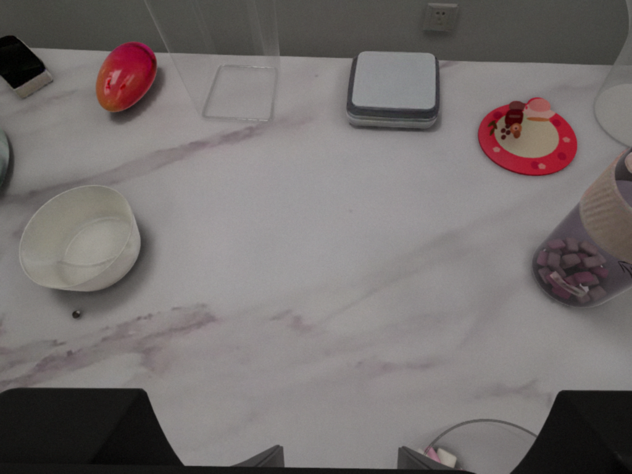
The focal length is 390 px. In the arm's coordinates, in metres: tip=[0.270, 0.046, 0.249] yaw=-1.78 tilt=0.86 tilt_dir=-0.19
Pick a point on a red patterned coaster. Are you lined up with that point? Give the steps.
Red patterned coaster: pixel (537, 152)
Going straight down, the gripper lands at: (343, 451)
Error right in the picture ≈ 0.237 m
Error up in the picture ≈ 0.316 m
Picture right, in the arm's axes = (cos(yaw), sin(yaw)) = (cos(-1.78), sin(-1.78)) = (-0.208, -0.978)
Picture up, in the arm's axes = (-sin(yaw), cos(yaw)) = (0.978, -0.208)
Move = error right · picture right + error up · picture up = 0.237 · (-0.208, -0.978) + 0.316 · (0.978, -0.208) = (0.260, -0.298) m
Target = tip + move = (0.270, 0.046) + (0.260, -0.298) = (0.530, -0.252) m
Distance to move = √(0.260² + (-0.298)²) = 0.395 m
Lined up (within 0.02 m)? 0.395 ≥ 0.02, so no
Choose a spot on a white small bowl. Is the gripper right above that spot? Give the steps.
White small bowl: pixel (67, 233)
Going straight down, the gripper lands at: (343, 451)
Error right in the picture ≈ -0.310 m
Error up in the picture ≈ 0.214 m
Picture right, in the arm's axes = (cos(yaw), sin(yaw)) = (cos(-1.78), sin(-1.78)) = (-0.208, -0.978)
Picture up, in the arm's axes = (-sin(yaw), cos(yaw)) = (0.978, -0.208)
Move = error right · picture right + error up · picture up = -0.310 · (-0.208, -0.978) + 0.214 · (0.978, -0.208) = (0.274, 0.259) m
Target = tip + move = (0.270, 0.046) + (0.274, 0.259) = (0.544, 0.305) m
Distance to move = √(0.274² + 0.259²) = 0.377 m
Lined up (within 0.02 m)? 0.377 ≥ 0.02, so no
